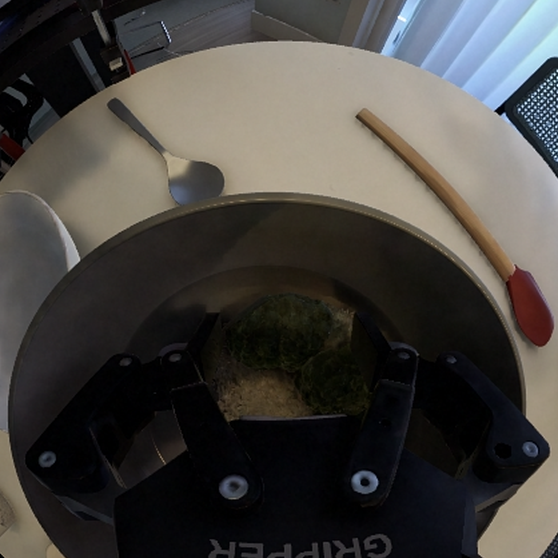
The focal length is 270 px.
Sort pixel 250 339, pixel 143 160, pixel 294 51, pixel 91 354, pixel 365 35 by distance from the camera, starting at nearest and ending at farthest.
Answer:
pixel 91 354, pixel 250 339, pixel 143 160, pixel 294 51, pixel 365 35

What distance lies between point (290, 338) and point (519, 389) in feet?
0.362

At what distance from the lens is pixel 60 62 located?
0.196 meters

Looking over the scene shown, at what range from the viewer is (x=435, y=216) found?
21.1cm

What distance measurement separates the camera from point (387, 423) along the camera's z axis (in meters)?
0.058

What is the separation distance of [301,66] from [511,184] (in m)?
0.282

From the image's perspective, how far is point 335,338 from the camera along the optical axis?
15.9 centimetres

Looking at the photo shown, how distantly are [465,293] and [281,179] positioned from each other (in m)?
0.160

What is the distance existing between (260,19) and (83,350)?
1828 millimetres

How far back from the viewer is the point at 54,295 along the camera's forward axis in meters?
0.061

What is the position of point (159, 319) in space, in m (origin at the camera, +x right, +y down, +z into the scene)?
(-0.070, 0.024, 0.150)

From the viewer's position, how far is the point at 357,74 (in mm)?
231

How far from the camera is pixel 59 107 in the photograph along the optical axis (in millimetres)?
259

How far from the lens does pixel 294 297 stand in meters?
0.142

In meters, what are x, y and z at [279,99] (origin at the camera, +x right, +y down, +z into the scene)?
(0.001, -0.166, 0.216)

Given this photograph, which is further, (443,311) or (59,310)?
(443,311)

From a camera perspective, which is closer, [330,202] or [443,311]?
[330,202]
